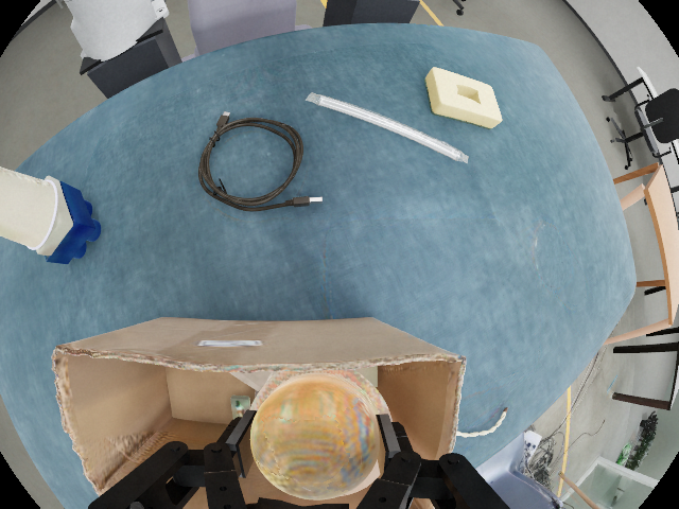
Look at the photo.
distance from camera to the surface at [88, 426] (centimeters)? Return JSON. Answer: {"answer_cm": 9.8}
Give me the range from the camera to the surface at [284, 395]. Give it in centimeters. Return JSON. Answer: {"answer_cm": 11.3}
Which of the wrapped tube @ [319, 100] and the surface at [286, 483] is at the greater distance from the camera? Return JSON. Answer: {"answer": "wrapped tube @ [319, 100]"}
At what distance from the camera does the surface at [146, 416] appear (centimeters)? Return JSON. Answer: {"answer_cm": 17.5}
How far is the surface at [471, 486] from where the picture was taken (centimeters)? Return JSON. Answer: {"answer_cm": 6.2}
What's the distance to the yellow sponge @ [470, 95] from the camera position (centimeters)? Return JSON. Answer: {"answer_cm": 32.1}
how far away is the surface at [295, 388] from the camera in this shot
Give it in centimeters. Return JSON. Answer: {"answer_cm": 11.7}
